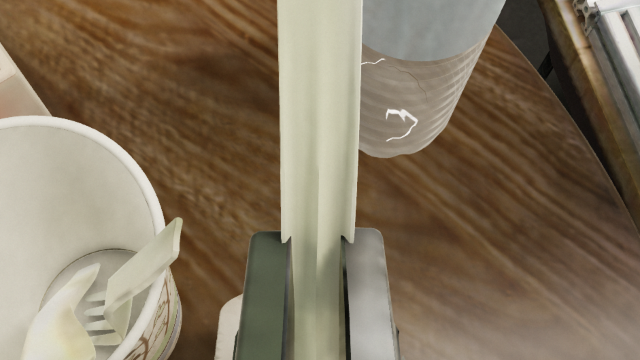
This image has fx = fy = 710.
**Say the depth of the surface at x=498, y=326. No need to be exact. Reply in plain English.**
From where the picture was taken, the surface at x=498, y=326 is about 31 centimeters away.

**Give me the range from the camera to the surface at x=188, y=125. No need to be exact. Reply in plain English.**
The distance between the lens and the surface at x=188, y=125 is 34 centimeters.

**Give me the depth of the surface at x=96, y=348. No need to be exact. Reply in plain English.**
In this image, the depth of the surface at x=96, y=348 is roughly 30 centimeters.

**Check if the surface at x=413, y=191 is closer to camera than the surface at x=296, y=290.**
no

**Compute the depth of the surface at x=36, y=36 in camera coordinates. No need to be exact. Reply in plain English.**
From the lens, the surface at x=36, y=36 is about 36 centimeters away.

